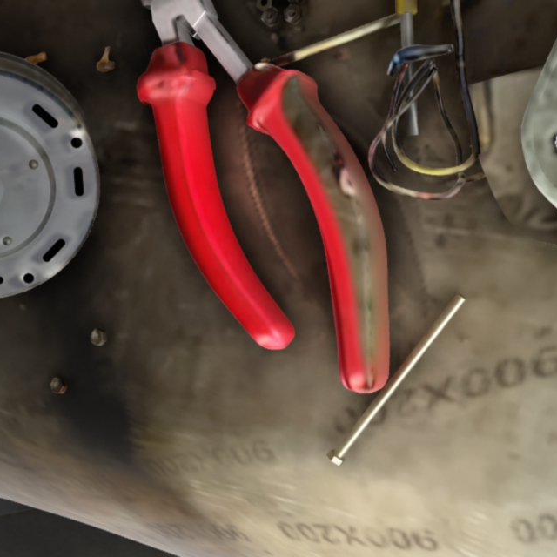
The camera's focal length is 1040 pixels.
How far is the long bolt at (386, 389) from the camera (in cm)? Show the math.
True span ~ 7.3 cm
Edge pixels: (332, 462), (459, 293)
Apparent span = sqrt((459 - 332)**2 + (462 - 293)**2) = 211 px
Depth = focal length * true span / apparent span = 1040 * 7.3 / 211 = 36.0 cm
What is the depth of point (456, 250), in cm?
34.9
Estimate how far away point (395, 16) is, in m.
0.360
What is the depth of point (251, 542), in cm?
44.9
